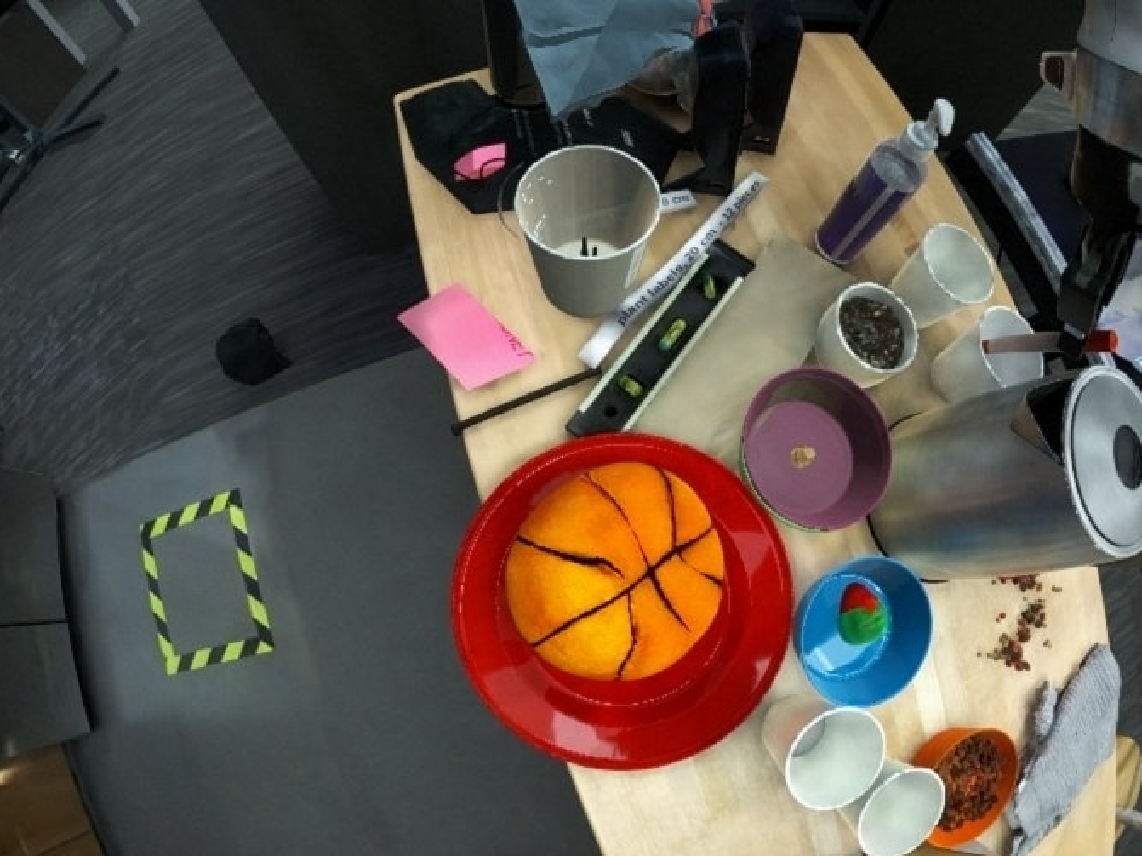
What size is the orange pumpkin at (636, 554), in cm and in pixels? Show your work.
Actual span: about 14.2 cm
Endpoints: (538, 653), (696, 495)
Apparent span = sqrt((696 - 538)^2 + (653 - 495)^2) = 223 px
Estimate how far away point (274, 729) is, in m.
1.276
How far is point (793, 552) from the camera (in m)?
0.433
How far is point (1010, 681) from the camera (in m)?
0.425
